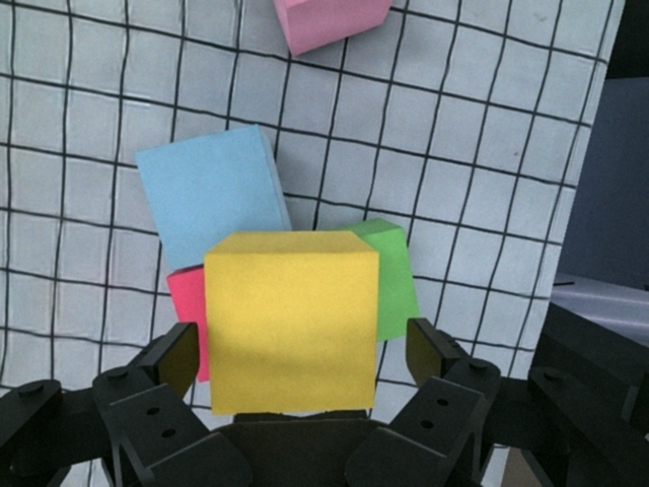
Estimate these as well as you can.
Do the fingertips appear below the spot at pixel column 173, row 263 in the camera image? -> Yes.
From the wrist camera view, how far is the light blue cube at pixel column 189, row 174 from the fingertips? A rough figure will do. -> approx 11 centimetres
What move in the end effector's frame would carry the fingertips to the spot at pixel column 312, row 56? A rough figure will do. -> Go 1 centimetre to the right, 16 centimetres up and 13 centimetres forward.
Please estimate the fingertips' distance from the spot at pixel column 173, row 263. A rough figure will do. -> Roughly 10 centimetres.
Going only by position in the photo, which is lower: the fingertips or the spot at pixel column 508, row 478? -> The spot at pixel column 508, row 478 is lower in the photo.
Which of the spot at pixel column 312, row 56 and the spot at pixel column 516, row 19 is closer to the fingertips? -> Closer one's the spot at pixel column 312, row 56.
